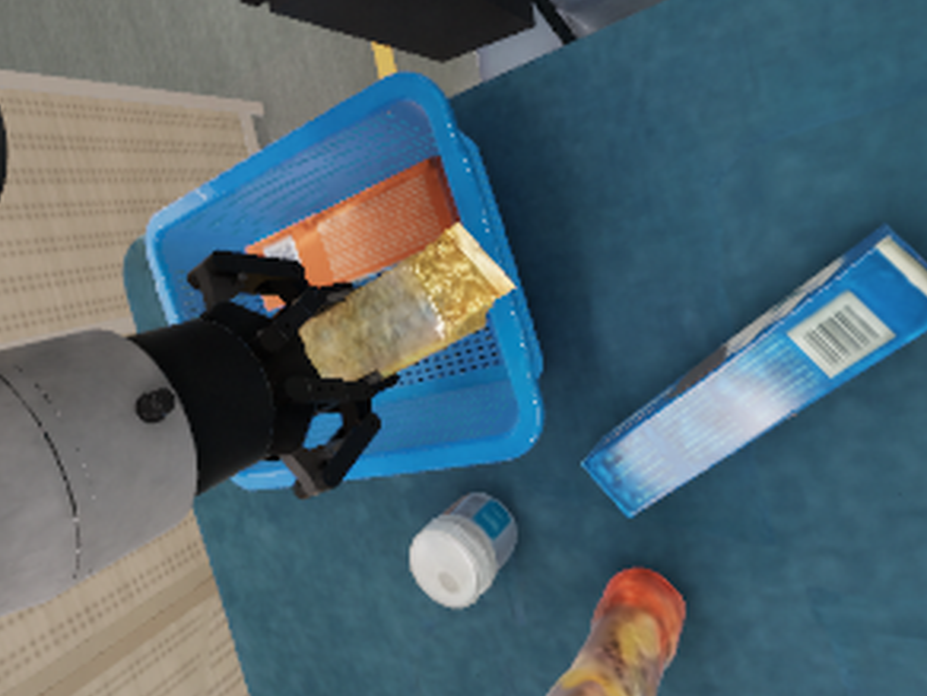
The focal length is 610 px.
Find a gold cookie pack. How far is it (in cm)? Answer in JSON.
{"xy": [439, 281], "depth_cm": 33.8}
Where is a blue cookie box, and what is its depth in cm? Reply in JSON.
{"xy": [661, 443], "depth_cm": 41.9}
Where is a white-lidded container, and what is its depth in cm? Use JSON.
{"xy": [500, 516], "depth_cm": 54.0}
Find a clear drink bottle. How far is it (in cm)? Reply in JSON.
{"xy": [620, 681], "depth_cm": 38.7}
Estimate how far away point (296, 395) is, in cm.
30.1
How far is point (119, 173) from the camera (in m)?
1.239
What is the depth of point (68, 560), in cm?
19.4
